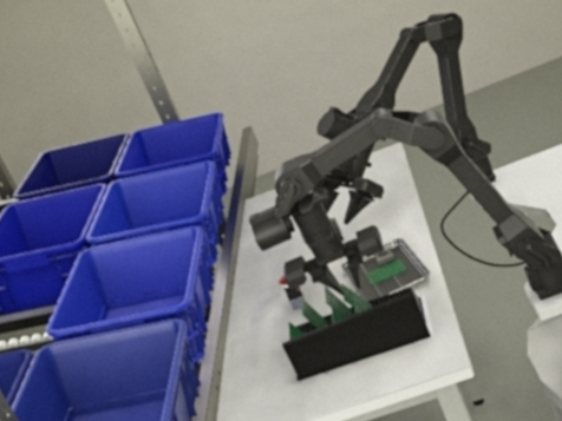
The distance between the lens and the black slotted rack near 385,316 is 1.8 m.
The range from the camera to the spot at pixel 285,181 is 1.7 m.
The z-distance from the camera to the spot at pixel 165,264 is 2.4 m.
Checking the spot at pixel 188,227 against the spot at pixel 311,270, the farther from the camera turns out to be the spot at pixel 188,227.
In the real scene, the spot at pixel 514,314 and the black slotted rack near 385,316 are separated by 1.8 m, point to point.
